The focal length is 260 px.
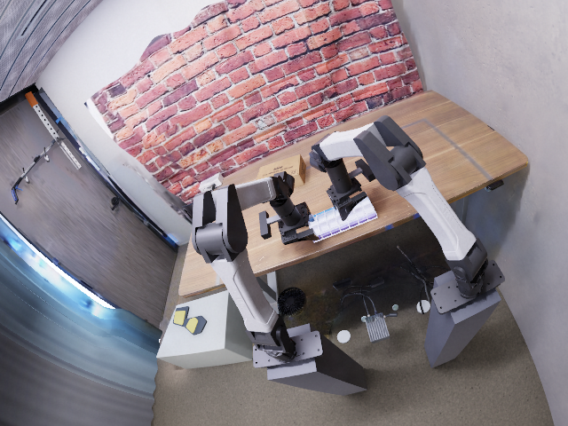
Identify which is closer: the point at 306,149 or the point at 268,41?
the point at 268,41

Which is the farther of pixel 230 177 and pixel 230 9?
pixel 230 177

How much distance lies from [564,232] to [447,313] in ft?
1.953

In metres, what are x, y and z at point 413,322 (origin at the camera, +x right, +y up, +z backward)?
(0.739, -0.627, -1.245)

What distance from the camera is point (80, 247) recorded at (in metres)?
1.596

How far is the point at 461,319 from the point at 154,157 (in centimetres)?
157.1

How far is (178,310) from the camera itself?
166.0 cm

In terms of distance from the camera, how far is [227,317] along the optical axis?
4.852ft

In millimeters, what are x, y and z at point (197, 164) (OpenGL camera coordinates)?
(-501, 280, -1407)

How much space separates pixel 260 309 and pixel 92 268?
6.251ft

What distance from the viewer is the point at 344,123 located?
127.6 centimetres

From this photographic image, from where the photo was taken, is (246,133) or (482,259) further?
(246,133)

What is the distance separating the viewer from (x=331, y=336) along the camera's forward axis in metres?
1.420

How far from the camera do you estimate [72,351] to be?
3.671 feet

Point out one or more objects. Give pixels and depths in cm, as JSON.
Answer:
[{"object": "floor fan", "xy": [293, 297], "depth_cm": 163.0}, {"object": "white power socket box", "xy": [204, 187], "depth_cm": 141.2}]

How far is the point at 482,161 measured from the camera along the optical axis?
715mm

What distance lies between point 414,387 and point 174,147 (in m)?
1.845

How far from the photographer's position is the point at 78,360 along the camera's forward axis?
112.7cm
